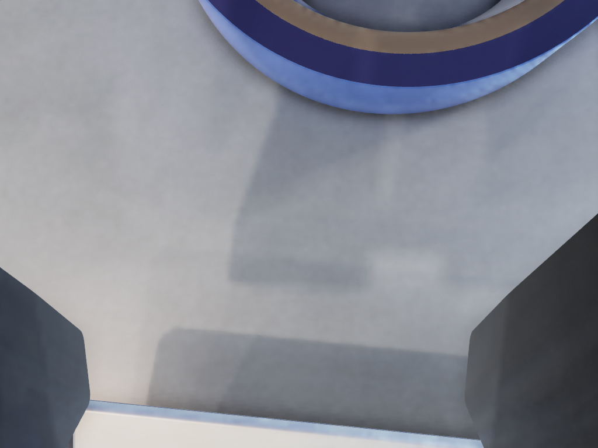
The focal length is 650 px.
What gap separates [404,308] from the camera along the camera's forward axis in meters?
0.140

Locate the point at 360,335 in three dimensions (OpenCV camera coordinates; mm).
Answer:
(13, 24, 140)

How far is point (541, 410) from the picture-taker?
0.223ft

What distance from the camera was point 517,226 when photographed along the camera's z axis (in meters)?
0.140

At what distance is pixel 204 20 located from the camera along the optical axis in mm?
142

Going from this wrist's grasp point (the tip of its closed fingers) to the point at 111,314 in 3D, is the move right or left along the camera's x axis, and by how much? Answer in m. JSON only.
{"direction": "left", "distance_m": 0.038}

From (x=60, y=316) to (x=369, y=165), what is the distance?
0.252ft

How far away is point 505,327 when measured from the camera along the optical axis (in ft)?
0.255

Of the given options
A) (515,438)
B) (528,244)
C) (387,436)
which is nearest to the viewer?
(515,438)

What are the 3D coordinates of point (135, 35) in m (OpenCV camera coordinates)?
(-0.036, -0.041, 0.142)

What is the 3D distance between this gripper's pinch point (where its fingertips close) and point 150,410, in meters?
0.031

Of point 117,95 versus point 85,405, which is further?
point 117,95

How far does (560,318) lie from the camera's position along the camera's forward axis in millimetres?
63

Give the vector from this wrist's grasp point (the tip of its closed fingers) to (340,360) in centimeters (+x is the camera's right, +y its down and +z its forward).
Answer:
(1.2, 0.9, 4.5)

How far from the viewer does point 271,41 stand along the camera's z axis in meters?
0.116

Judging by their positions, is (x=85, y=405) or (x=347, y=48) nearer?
(x=85, y=405)

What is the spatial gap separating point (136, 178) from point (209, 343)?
39 mm

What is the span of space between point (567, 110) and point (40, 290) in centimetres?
12.1

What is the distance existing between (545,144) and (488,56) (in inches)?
1.32

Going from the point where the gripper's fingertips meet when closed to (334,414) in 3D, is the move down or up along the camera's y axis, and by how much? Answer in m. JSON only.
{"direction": "down", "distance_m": 0.021}

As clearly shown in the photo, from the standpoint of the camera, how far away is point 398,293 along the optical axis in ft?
0.460

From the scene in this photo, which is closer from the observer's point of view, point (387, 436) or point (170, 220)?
point (387, 436)

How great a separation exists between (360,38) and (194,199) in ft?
0.166

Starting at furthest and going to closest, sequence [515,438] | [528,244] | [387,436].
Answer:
[528,244] > [387,436] > [515,438]

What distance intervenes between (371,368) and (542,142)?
0.061 metres

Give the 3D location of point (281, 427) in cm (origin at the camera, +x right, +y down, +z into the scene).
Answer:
(-0.3, 3.5, 11.1)

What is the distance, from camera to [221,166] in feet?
0.464
